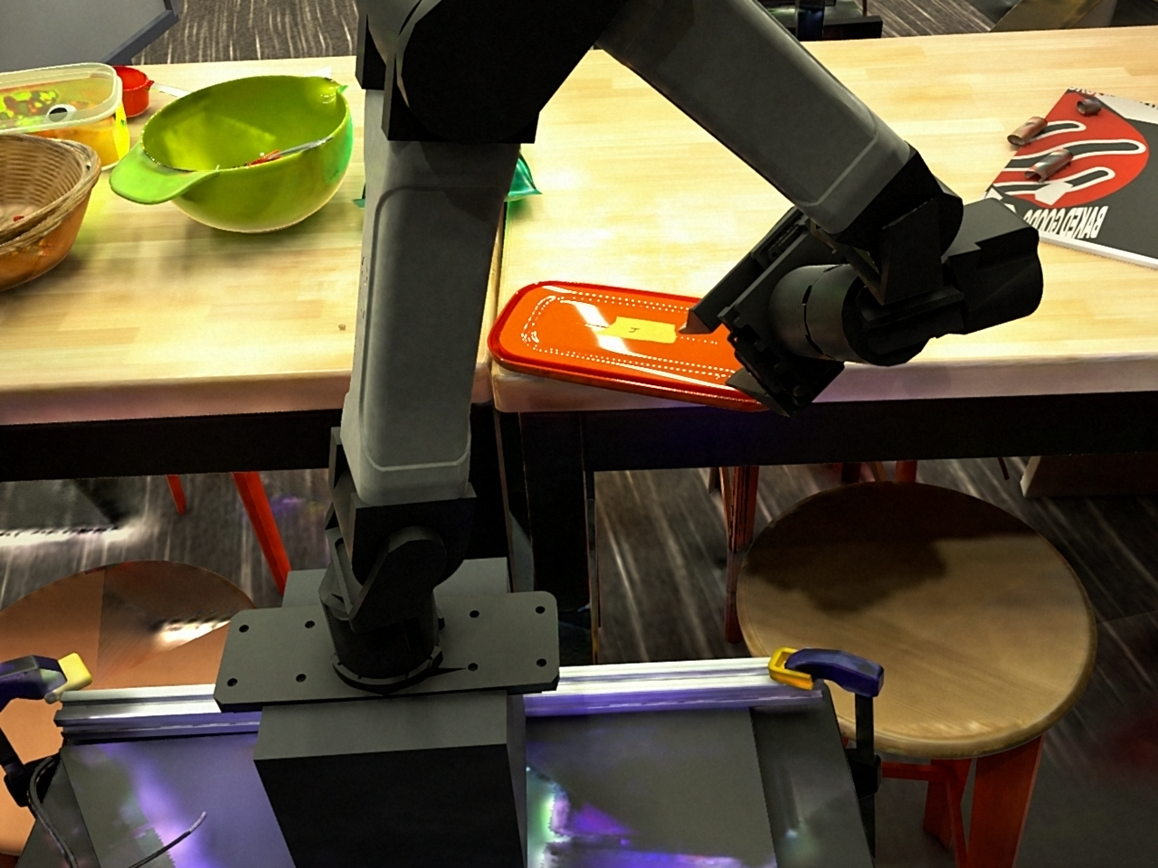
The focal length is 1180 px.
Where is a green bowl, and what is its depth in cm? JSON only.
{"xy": [194, 135], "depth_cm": 110.6}
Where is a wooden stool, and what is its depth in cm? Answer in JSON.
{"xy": [868, 551], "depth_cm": 115.3}
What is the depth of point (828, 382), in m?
0.769
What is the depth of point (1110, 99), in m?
1.182
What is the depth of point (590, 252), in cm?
101.9
